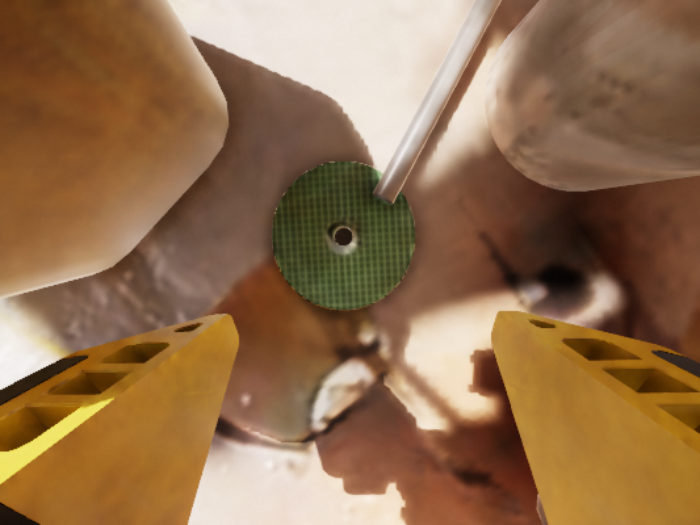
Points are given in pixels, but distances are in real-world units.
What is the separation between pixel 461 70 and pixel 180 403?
0.551 feet

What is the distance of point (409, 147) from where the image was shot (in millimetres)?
135

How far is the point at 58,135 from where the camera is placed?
0.072 meters

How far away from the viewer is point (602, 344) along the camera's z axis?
69 millimetres

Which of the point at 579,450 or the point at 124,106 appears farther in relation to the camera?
the point at 124,106

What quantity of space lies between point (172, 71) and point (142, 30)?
0.016 metres

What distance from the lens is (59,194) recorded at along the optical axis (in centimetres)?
8.6

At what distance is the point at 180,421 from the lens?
0.073m

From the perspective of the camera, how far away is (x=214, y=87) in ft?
0.404

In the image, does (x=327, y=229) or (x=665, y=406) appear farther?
(x=327, y=229)

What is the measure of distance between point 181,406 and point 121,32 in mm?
90

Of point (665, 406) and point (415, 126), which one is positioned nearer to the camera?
point (665, 406)

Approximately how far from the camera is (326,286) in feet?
0.487

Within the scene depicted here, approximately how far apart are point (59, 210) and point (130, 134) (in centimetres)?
3.1

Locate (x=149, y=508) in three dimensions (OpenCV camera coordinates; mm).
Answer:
(-42, 52, 63)

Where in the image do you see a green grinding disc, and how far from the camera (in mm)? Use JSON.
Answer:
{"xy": [374, 272], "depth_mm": 147}

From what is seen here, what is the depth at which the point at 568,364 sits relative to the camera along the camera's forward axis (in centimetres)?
6.1

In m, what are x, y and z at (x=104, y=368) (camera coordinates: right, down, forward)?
(-0.053, 0.023, 0.065)
